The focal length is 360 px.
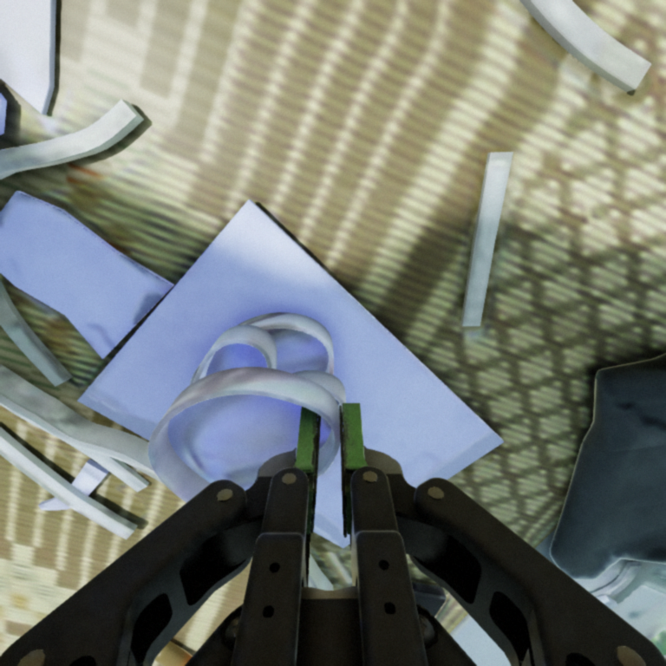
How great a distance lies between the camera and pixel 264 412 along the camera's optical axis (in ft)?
0.508

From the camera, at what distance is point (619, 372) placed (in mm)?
210

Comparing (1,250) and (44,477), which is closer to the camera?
(1,250)

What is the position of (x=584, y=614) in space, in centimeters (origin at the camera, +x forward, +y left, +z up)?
(7.5, -5.3, -5.9)

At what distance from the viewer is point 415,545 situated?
107 mm

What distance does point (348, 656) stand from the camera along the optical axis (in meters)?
0.072

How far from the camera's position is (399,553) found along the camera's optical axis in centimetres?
8.5

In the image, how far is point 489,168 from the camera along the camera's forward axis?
17.6cm

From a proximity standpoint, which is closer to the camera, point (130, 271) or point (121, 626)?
point (121, 626)

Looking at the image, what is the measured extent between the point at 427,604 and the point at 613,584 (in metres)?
0.160

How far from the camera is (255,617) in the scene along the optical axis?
72 mm

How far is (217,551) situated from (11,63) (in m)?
0.218

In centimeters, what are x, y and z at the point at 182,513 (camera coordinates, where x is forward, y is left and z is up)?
(9.9, 4.2, -5.0)

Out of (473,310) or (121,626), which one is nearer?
(121,626)

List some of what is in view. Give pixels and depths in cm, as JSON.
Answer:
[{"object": "foam strip", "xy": [16, 457], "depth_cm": 23.9}]

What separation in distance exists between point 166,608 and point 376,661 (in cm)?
5.9

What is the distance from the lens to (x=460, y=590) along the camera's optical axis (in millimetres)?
101

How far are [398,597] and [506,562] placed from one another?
1.16 inches
